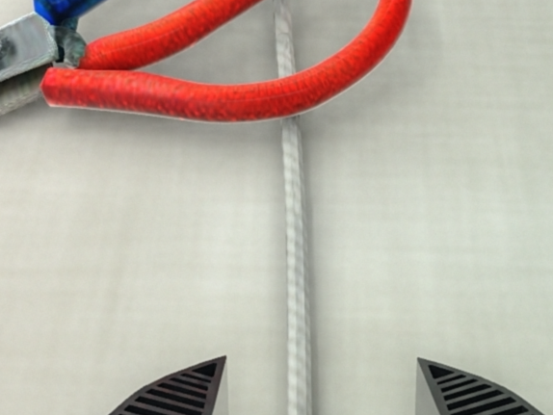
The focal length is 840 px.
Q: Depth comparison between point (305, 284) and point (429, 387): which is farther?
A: As for point (305, 284) and point (429, 387), the farther away is point (305, 284).
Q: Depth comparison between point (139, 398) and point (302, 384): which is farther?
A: As for point (139, 398) and point (302, 384), the farther away is point (302, 384).
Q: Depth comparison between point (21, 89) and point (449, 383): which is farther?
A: As for point (21, 89) and point (449, 383), the farther away is point (21, 89).
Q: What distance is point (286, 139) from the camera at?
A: Point (286, 139) lies at roughly 9.4 inches from the camera.
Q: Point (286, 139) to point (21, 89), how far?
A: The distance from point (286, 139) to point (21, 89) is 3.2 inches.
